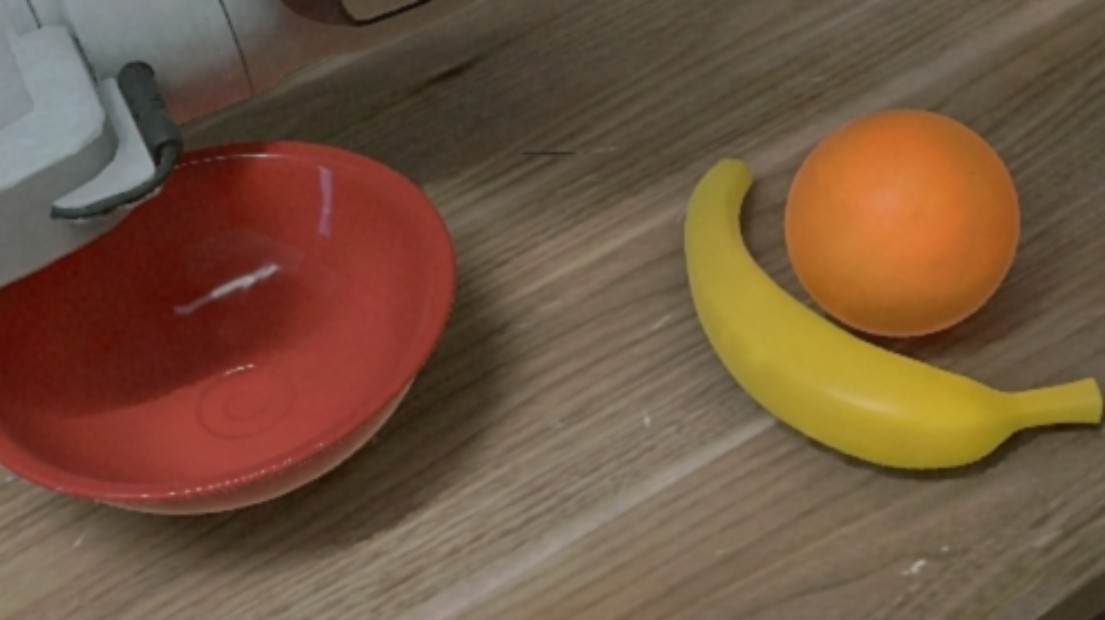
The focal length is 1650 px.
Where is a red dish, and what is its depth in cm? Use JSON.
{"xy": [72, 372], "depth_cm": 56.6}
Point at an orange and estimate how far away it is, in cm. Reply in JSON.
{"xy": [884, 220], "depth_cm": 51.9}
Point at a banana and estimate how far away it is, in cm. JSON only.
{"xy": [940, 426], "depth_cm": 50.6}
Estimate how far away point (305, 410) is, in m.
0.563
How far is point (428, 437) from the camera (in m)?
0.558
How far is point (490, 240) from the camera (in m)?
0.625
